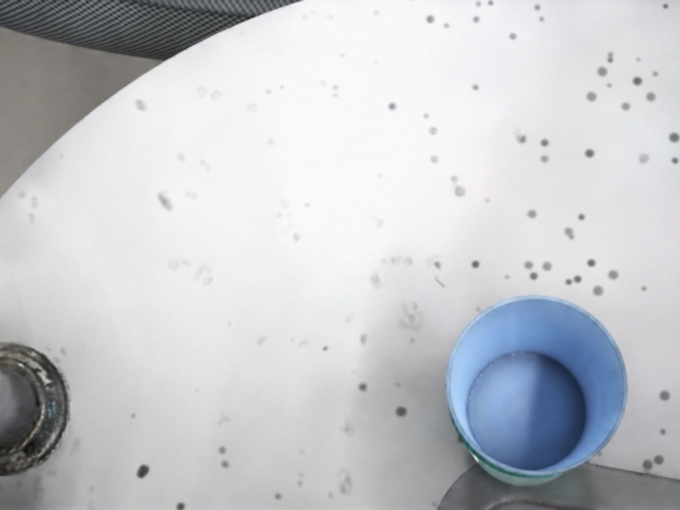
dist pixel x=653, y=506 to the blue cup @ x=549, y=398 (meters) = 0.05
pixel x=516, y=500 to pixel x=525, y=402 straight line (meters) = 0.04
pixel x=653, y=506 observed depth (meters) = 0.48
nearest pick (pixel x=543, y=391, pixel x=32, y=0) = pixel x=543, y=391
pixel x=602, y=359 or pixel x=516, y=500 in front = pixel x=602, y=359
foreground pick, the blue cup @ x=549, y=398 vs pixel x=64, y=21 = blue cup @ x=549, y=398
